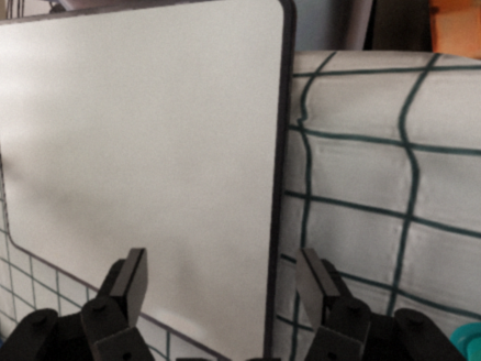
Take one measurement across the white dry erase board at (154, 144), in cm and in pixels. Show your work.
Real span ≈ 22.8 cm
Edge pixels: (138, 1), (176, 335)
Apparent span = sqrt((176 - 138)^2 + (335 - 1)^2) = 336 px
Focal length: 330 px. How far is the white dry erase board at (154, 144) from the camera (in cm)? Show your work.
Distance from the camera = focal length * real span / apparent span = 330 * 22.8 / 336 = 22.4 cm
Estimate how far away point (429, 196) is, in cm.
14.5
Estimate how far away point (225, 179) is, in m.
0.19
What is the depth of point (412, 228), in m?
0.15
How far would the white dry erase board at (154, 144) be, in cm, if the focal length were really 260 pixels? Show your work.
Distance from the camera = focal length * real span / apparent span = 260 * 22.8 / 336 = 17.6 cm
